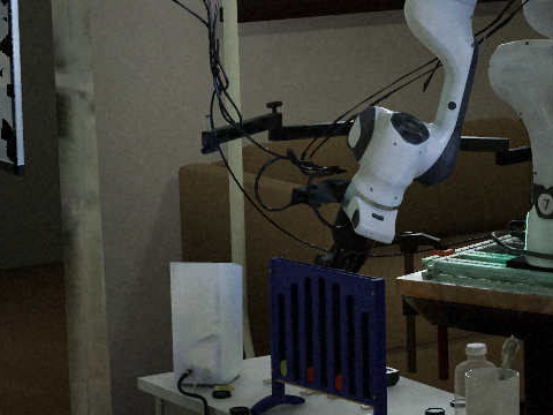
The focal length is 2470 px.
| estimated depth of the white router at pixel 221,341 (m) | 4.1 |
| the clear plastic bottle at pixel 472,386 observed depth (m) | 3.5 |
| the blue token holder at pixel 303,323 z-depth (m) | 3.9 |
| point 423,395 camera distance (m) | 4.0 |
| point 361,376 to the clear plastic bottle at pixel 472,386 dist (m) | 0.3 |
